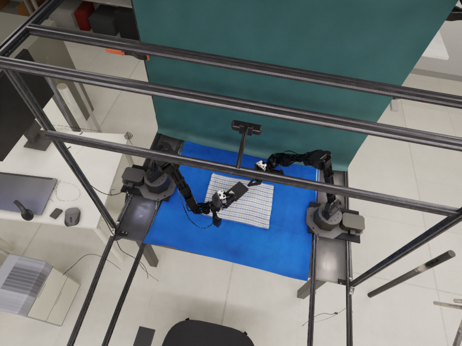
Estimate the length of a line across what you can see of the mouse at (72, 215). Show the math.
True size ≈ 9.7 cm
Endpoints: (72, 207), (72, 226)
Size in the image = 226 - 207 = 19 px
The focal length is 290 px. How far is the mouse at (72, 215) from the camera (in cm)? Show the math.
Distance = focal length * true size / size in the image = 290 * 9.7 / 19 = 148.1 cm
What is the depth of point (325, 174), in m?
1.341
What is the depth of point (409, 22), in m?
1.072
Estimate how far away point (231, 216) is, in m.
1.580
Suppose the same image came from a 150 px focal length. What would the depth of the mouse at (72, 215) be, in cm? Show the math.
Distance = focal length * true size / size in the image = 150 * 9.7 / 19 = 76.6 cm
